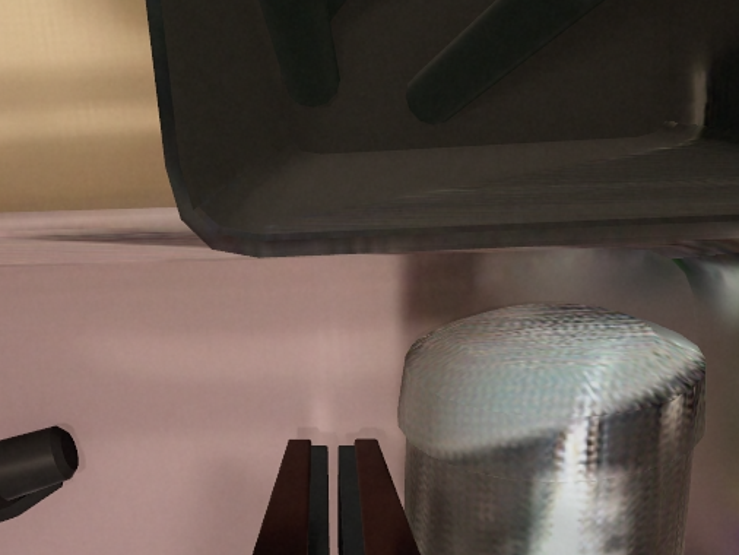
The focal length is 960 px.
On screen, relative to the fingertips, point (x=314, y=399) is higher.
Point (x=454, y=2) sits 4 in from the gripper's fingertips.
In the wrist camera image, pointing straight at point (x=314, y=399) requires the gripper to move up.
